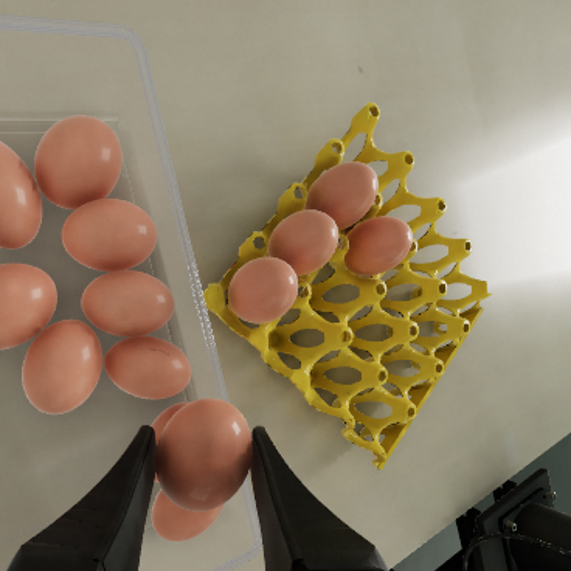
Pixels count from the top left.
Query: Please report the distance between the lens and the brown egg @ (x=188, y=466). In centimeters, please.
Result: 9.6 cm
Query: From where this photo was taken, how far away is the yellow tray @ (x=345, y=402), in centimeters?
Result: 24.8 cm
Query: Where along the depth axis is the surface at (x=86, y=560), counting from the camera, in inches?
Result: 1.8 in
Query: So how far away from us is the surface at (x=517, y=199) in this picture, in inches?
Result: 18.8 in
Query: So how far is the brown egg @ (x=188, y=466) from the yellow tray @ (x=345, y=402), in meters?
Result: 0.174 m
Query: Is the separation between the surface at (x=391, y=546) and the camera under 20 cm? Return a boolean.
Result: false
